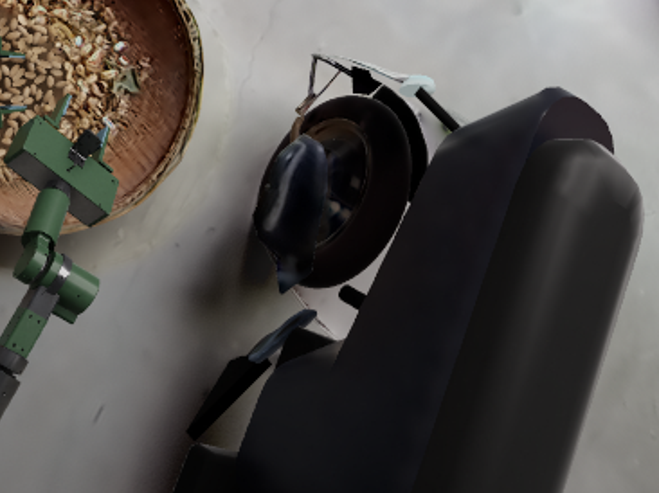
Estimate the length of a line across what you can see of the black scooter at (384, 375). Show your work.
Real size ≈ 54.8 cm
Endpoints: (263, 337), (579, 437)
Apparent size = sqrt((579 - 263)^2 + (437 - 337)^2) = 331 px
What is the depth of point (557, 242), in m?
1.232
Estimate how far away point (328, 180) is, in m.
1.623
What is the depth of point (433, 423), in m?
1.238
